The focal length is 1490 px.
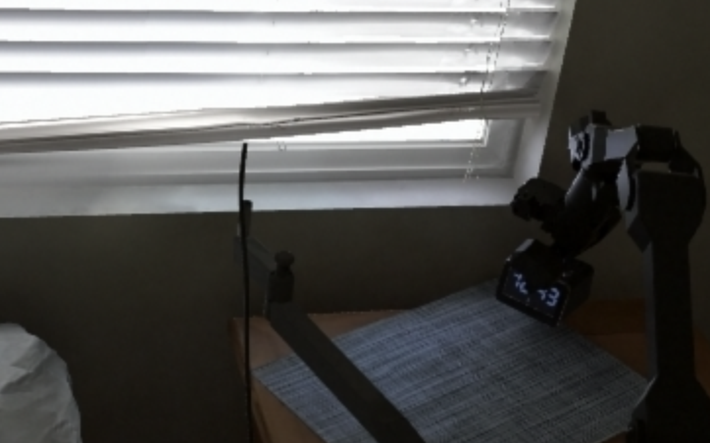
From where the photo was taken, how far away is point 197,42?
1.857 m

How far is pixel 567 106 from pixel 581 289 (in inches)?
9.77

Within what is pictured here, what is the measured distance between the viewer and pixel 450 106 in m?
2.002

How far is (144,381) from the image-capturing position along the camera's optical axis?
208.5 centimetres

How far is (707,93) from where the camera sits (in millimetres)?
2070

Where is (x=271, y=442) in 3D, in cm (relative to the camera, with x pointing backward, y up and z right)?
(-176.1, -25.9, -9.8)

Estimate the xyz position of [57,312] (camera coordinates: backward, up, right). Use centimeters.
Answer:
(-198.7, -12.1, -39.5)

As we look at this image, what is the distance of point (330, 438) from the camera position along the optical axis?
5.813 feet

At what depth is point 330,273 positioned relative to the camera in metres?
2.069

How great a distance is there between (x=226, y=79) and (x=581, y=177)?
1.526ft

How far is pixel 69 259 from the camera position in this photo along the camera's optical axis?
1.948 meters

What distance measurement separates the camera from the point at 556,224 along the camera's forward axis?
1.912 meters

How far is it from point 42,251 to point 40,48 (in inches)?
10.96

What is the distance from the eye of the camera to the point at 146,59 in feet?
6.127

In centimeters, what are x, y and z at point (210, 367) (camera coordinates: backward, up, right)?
(-210.2, -20.5, -20.3)
